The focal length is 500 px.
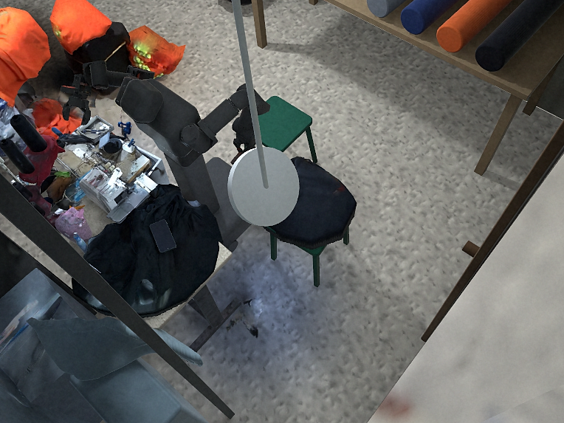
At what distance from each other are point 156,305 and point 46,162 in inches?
36.82

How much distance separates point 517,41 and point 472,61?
23.5cm

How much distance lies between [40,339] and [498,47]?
2.539 metres

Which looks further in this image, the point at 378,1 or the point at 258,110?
the point at 378,1

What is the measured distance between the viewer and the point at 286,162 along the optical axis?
5.068 feet

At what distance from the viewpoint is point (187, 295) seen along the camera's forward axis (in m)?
2.185

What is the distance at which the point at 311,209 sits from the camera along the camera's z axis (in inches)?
102.61

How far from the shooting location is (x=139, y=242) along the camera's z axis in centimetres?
226.9

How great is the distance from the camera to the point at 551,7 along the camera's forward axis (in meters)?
2.741

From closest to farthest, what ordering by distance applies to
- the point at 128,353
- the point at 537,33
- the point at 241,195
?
the point at 241,195
the point at 128,353
the point at 537,33

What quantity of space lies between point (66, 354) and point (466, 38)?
2474mm

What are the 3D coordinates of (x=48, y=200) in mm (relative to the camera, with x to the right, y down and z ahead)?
(-1161, -55, 2482)

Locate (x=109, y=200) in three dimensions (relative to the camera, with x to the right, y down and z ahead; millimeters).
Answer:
(-794, -51, 2302)

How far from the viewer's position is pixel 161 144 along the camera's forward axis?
2333 millimetres

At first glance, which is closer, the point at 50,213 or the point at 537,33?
the point at 50,213

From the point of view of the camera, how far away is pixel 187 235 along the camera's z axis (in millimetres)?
2312

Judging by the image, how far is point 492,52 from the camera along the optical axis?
2.593 m
